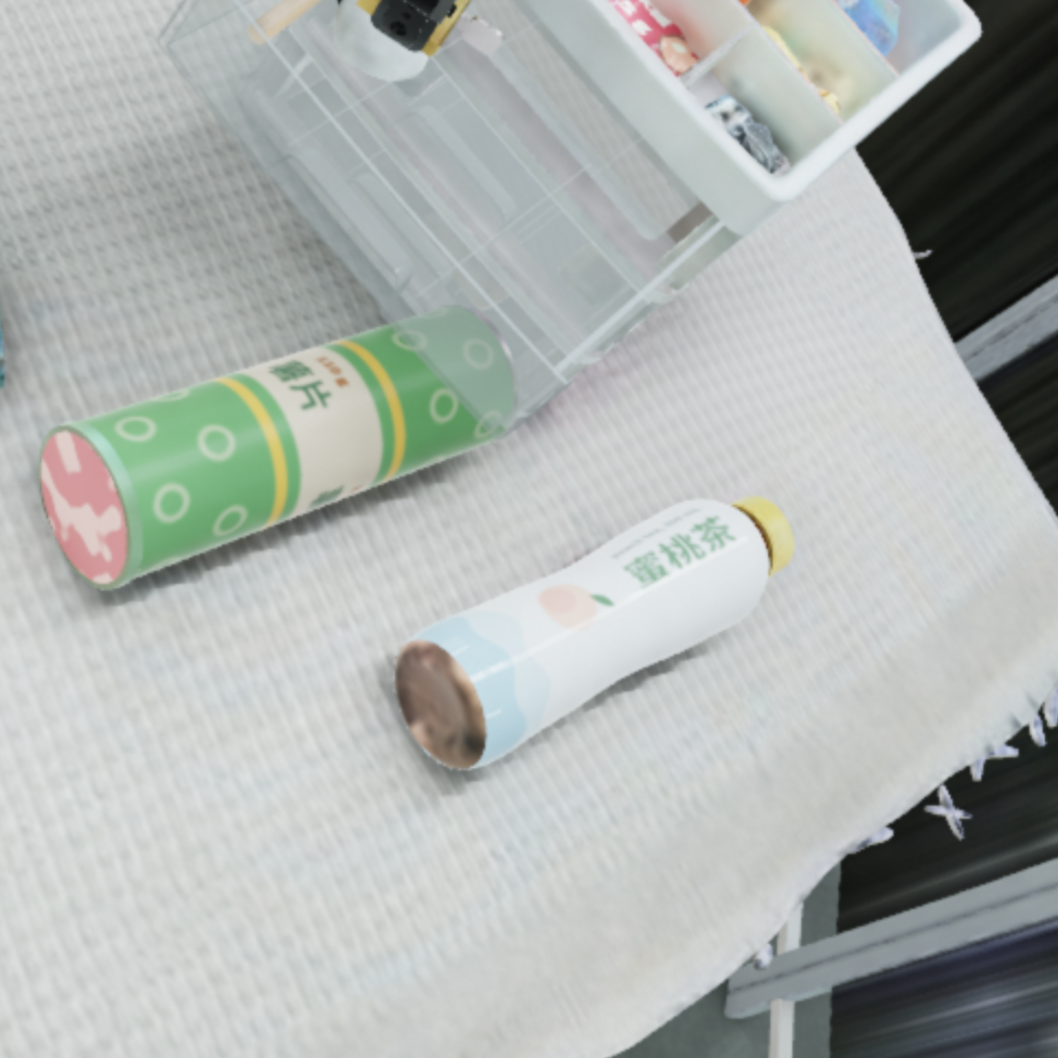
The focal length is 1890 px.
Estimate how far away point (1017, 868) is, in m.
1.451
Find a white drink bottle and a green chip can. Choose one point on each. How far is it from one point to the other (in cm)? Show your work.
White drink bottle: at (490, 694), depth ≈ 76.6 cm
Green chip can: at (200, 446), depth ≈ 74.2 cm
Gap across the image ≈ 15.3 cm
Depth gap = 76.6 − 74.2 = 2.4 cm
Distance = √(gap across the image² + depth gap²) = √(15.3² + 2.4²) = 15.5 cm
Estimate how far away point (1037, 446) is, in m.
1.643
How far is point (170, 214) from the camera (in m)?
0.869
